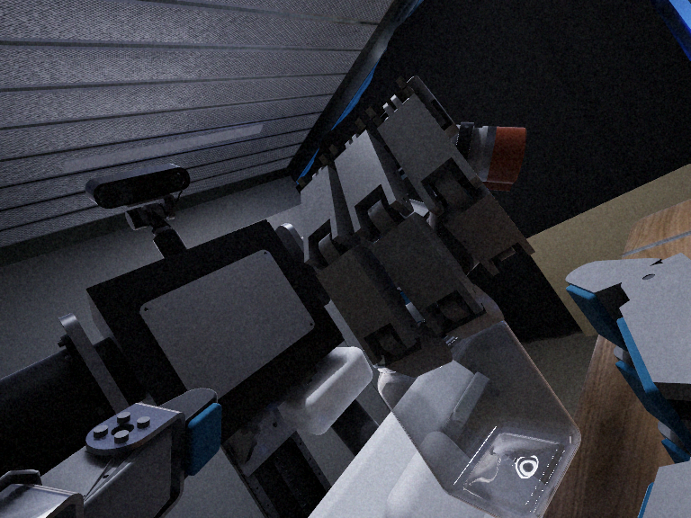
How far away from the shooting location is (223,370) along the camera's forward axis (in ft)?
1.613

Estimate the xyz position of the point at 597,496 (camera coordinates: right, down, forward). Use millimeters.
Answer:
(214, 202, 279)

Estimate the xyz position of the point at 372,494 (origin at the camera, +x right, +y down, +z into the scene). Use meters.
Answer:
(0.040, 0.358, 0.501)

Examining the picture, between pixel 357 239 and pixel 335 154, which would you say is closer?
pixel 357 239

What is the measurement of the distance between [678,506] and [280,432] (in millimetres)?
773

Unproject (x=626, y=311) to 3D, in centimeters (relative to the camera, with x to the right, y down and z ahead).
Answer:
(7.4, 1.4, 8.7)

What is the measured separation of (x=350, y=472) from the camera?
52.5 centimetres

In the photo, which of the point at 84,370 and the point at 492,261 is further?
the point at 84,370

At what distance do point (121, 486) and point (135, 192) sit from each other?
0.582m

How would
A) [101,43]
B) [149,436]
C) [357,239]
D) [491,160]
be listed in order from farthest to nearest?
1. [101,43]
2. [491,160]
3. [357,239]
4. [149,436]

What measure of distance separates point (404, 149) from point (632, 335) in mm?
127

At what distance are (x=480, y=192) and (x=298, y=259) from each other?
21.13 inches

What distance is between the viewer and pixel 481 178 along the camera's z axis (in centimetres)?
42.8

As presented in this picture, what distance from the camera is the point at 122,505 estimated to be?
3.75 inches

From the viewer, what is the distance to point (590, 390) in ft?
1.285

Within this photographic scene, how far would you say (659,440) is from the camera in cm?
29.1

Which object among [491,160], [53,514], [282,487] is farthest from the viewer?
[282,487]

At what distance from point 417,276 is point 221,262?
1.537ft

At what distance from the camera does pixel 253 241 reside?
1.992ft

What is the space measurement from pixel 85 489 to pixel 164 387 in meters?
0.418

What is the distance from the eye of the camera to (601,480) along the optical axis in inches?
11.39

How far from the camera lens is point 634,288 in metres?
0.094

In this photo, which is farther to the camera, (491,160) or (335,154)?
(491,160)
